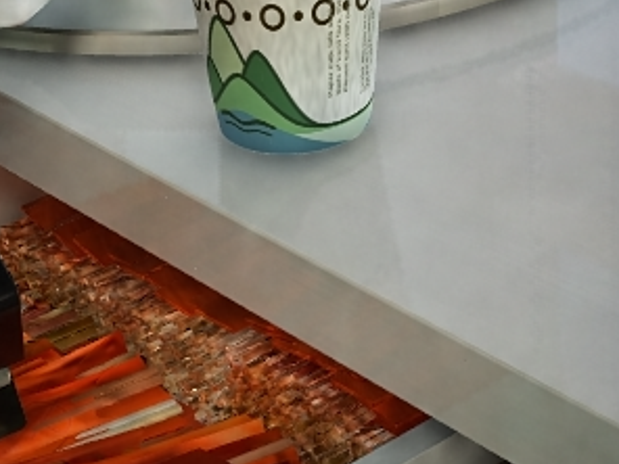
Question: depth from camera for the patterned paper cup at [316, 44]
Answer: about 78.2cm

Question: How far away from the viewer does pixel [385, 3] sit?
Answer: about 89.2cm

Question: How much is the distance from pixel [111, 93] to the patterned paper cup at [316, 44]?
Answer: about 11.9cm

Question: Can you tell me which is farther away, pixel [571, 354] or pixel [111, 93]?
Answer: pixel [111, 93]

Question: I want to know how far pixel [28, 391] is from the camera.
Answer: about 90.5cm

